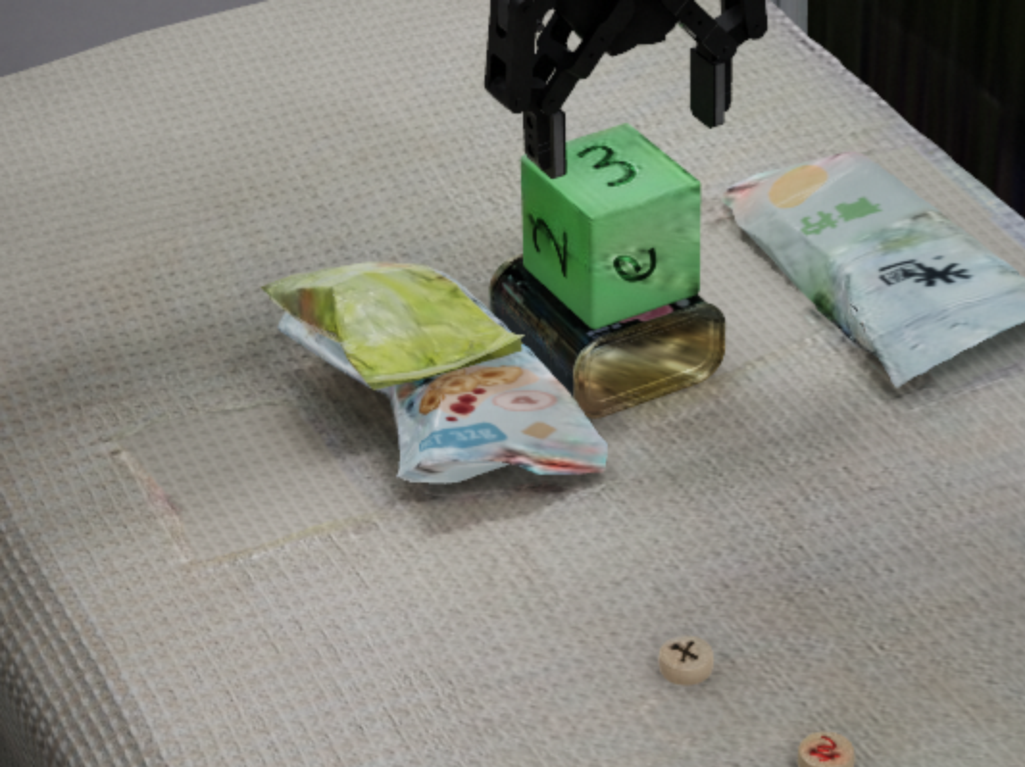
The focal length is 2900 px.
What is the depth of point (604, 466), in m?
1.455
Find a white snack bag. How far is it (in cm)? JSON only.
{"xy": [866, 281], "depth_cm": 155.1}
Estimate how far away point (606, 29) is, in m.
1.387
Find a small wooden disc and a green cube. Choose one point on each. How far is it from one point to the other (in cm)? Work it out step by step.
Small wooden disc: pixel (689, 662), depth ≈ 132.7 cm
Green cube: pixel (622, 222), depth ≈ 145.1 cm
Difference across the image ≈ 21.0 cm
Depth difference = 145.1 - 132.7 = 12.4 cm
Distance = √(difference across the image² + depth difference²) = √(21.0² + 12.4²) = 24.4 cm
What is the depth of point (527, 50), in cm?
137.5
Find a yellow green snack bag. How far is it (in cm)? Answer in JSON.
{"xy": [370, 304], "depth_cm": 143.8}
